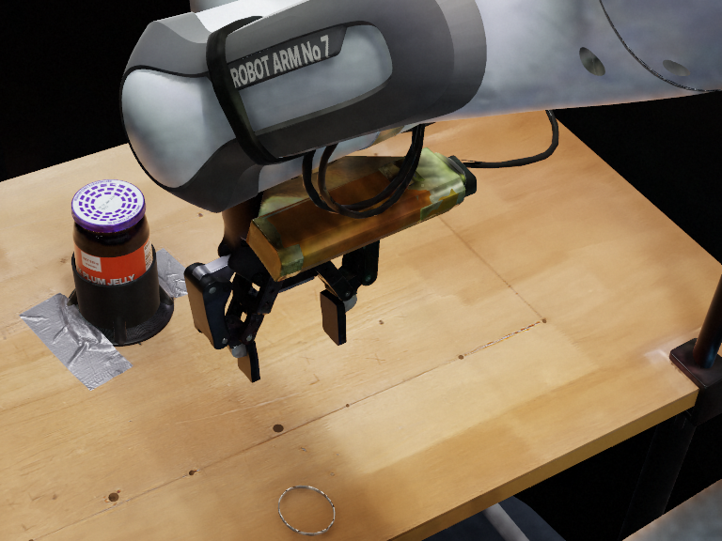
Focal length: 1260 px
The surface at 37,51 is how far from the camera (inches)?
The estimated depth of the surface at 37,51 from the camera is 64 inches.

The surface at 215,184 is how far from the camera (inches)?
The estimated depth of the surface at 215,184 from the camera is 24 inches.

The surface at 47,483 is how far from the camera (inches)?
The estimated depth of the surface at 47,483 from the camera is 43 inches.

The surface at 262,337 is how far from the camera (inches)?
The estimated depth of the surface at 262,337 from the camera is 48 inches.

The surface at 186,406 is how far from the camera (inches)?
The estimated depth of the surface at 186,406 from the camera is 45 inches.

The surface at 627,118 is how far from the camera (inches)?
The estimated depth of the surface at 627,118 from the camera is 60 inches.

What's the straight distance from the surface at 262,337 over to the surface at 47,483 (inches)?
As the crow flies, the surface at 262,337 to the surface at 47,483 is 10 inches.

